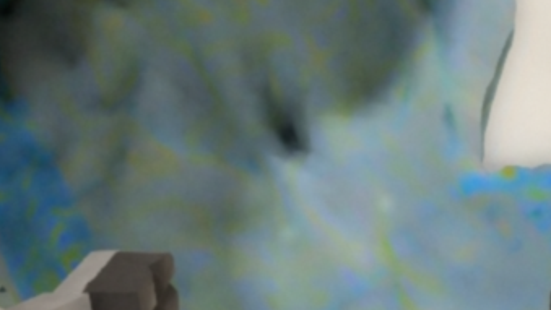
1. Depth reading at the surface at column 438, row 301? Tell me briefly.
About 279 mm from the camera.
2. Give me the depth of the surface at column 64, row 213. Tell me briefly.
Approximately 265 mm.
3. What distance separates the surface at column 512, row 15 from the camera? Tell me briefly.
I'd say 236 mm.
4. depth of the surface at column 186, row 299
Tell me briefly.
The camera is 271 mm from the surface at column 186, row 299.
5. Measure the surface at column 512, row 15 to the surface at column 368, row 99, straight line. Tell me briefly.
Around 75 mm, point to point.
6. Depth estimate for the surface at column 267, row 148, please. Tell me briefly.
The surface at column 267, row 148 sits about 260 mm away.
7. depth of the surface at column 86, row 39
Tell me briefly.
The depth is 262 mm.
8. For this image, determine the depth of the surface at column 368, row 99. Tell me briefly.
It's about 255 mm away.
